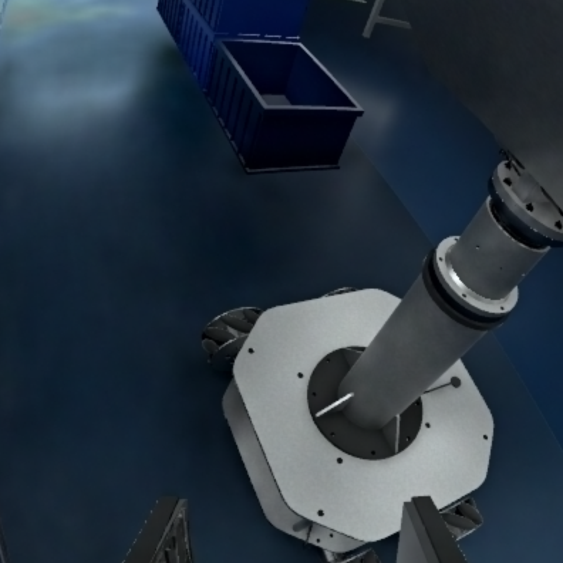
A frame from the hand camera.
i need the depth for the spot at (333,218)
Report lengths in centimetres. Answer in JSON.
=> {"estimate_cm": 173.0}
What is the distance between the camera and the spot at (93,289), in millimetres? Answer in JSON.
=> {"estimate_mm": 1287}
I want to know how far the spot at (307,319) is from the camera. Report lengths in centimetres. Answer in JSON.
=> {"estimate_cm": 101.0}
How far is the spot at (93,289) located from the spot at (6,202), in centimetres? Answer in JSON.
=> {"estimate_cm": 50.7}
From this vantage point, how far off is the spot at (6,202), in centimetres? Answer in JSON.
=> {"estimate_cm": 140.7}
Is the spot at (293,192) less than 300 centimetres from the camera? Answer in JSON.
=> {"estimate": true}
